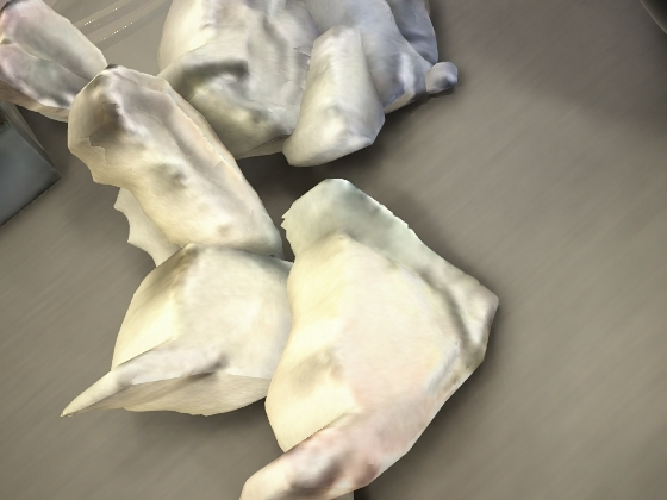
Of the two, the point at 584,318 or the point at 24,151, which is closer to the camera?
the point at 584,318

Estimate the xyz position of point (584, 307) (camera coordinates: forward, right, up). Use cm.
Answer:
(26.6, 8.4, -1.9)

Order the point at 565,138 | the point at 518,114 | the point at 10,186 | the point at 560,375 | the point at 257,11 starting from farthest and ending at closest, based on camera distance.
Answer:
1. the point at 10,186
2. the point at 257,11
3. the point at 518,114
4. the point at 565,138
5. the point at 560,375

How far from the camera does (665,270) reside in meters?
0.26

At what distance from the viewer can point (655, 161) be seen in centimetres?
29.1

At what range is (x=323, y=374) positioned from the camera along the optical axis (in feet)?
0.80

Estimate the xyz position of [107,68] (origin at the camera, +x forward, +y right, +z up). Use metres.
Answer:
(0.298, -0.083, 0.067)

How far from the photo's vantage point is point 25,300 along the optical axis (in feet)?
1.39

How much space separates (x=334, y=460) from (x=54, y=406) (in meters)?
0.19

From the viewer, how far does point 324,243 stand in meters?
0.29

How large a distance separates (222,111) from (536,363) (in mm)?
167

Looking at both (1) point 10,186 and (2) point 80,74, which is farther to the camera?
(1) point 10,186

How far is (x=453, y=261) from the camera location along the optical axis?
1.002ft

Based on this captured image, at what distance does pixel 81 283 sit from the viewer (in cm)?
41.0

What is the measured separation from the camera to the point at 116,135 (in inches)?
11.27

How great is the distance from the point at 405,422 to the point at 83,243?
0.856 ft

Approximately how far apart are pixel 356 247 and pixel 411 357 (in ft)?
0.17

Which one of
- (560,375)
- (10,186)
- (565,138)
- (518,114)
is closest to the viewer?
(560,375)

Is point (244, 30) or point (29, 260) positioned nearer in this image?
point (244, 30)

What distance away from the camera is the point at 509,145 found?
33.2 centimetres

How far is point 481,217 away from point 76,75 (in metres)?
0.18

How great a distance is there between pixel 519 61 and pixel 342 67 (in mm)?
83

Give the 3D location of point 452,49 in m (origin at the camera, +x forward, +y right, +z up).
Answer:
(0.393, 0.059, 0.099)
